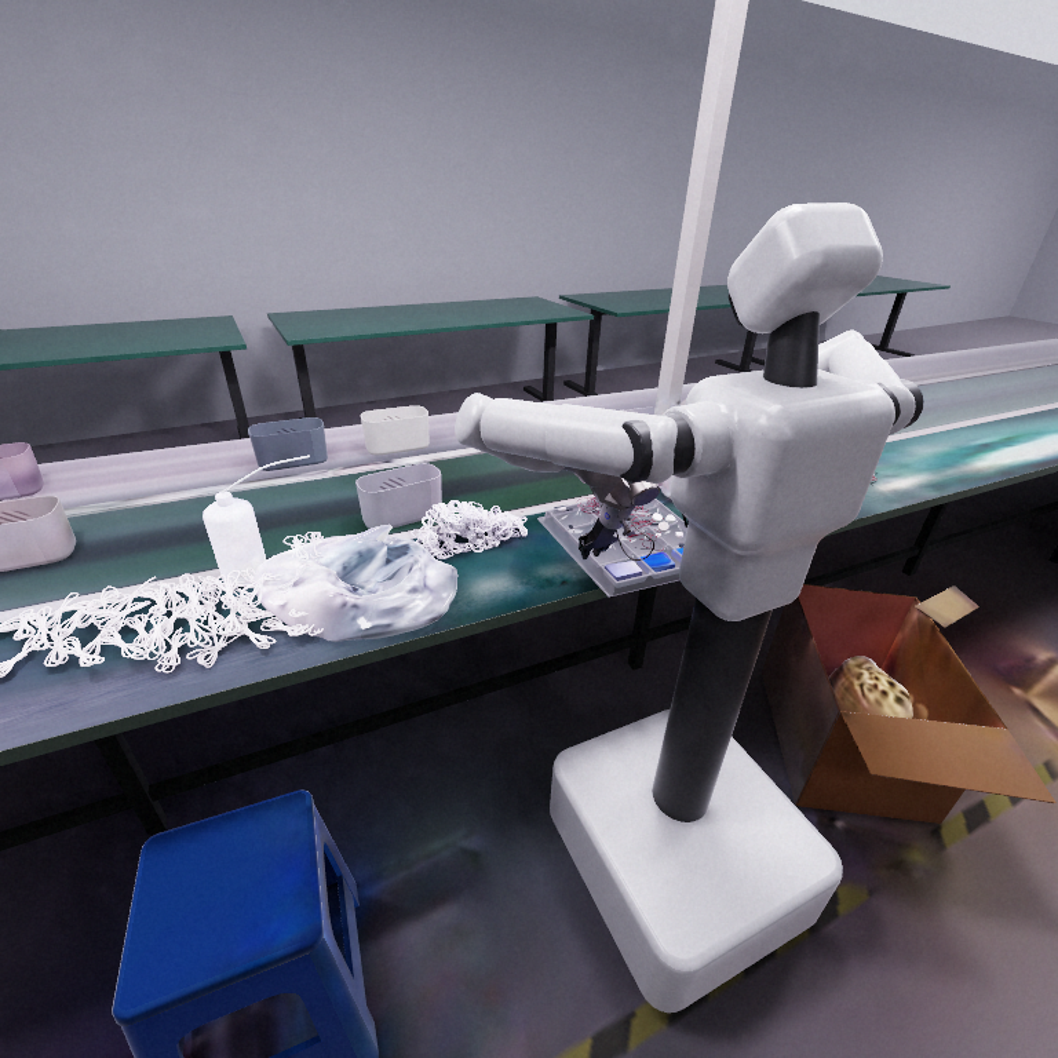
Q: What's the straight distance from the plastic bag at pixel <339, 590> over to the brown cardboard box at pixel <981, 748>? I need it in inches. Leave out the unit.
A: 59.0
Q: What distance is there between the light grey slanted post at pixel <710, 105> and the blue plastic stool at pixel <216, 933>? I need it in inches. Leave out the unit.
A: 71.1
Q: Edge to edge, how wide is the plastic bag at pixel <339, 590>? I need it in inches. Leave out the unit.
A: 14.4
